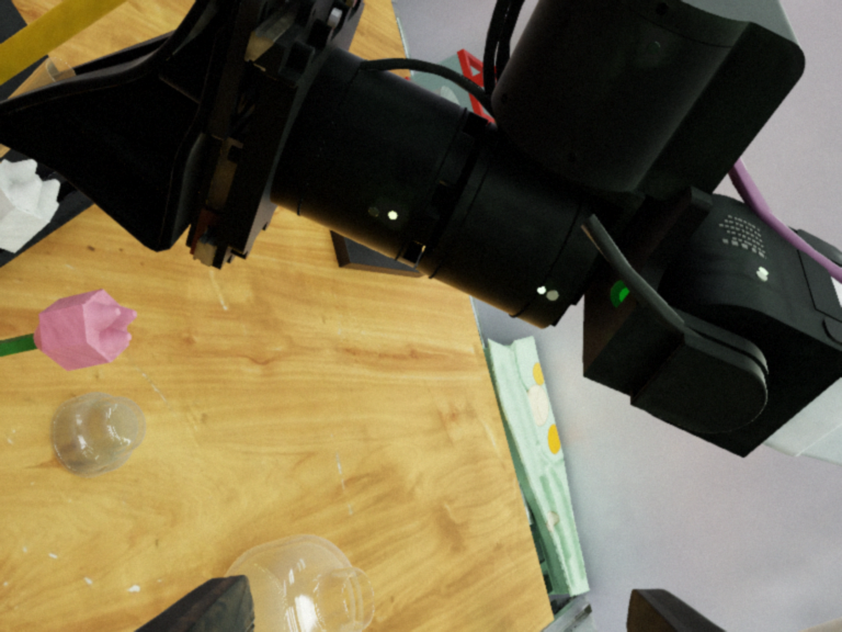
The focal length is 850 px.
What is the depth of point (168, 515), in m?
0.43
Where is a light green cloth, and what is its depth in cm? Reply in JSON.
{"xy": [507, 381], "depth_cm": 86.0}
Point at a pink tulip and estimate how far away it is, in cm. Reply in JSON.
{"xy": [79, 335], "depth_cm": 23.8}
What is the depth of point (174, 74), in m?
0.26
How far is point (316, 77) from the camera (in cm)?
26.6
